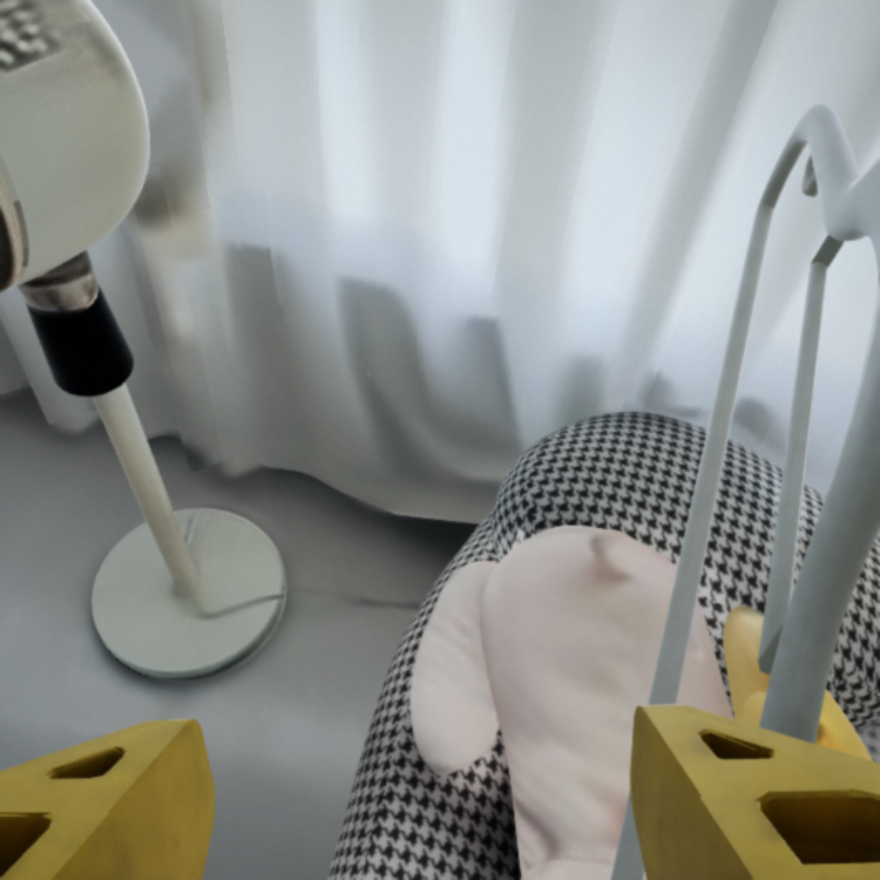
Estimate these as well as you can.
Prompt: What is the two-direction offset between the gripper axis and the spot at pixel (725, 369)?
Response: 9.7 cm to the right, 3.4 cm down

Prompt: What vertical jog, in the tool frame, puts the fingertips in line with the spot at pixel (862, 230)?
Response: 3.5 cm up

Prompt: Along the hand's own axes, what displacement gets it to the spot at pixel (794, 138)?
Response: 13.1 cm to the right, 3.2 cm up, 26.5 cm forward

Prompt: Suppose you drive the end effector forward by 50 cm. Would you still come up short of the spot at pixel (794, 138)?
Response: no

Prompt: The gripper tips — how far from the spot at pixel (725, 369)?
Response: 22.6 cm

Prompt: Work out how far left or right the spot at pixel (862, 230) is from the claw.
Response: 8.5 cm to the right

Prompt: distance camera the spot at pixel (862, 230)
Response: 17.0 cm

